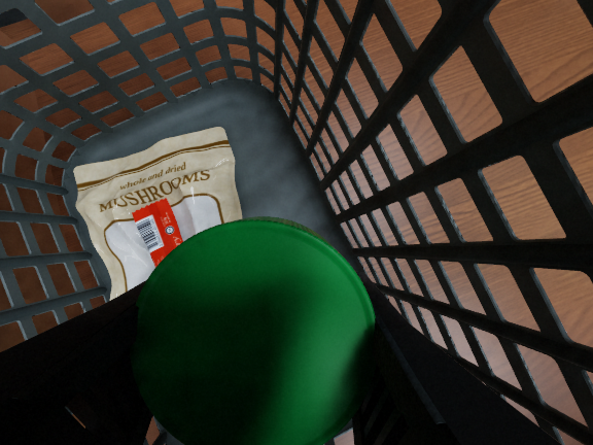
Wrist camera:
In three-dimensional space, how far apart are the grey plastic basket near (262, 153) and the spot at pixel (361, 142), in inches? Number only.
5.6
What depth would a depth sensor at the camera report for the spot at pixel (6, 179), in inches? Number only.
7.3
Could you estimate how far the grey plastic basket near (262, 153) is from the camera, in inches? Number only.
10.3
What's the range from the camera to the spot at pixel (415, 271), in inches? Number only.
6.0
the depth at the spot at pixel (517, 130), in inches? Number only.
2.6
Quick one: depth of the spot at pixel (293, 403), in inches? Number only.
2.6
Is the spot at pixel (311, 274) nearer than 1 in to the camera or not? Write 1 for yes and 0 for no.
0
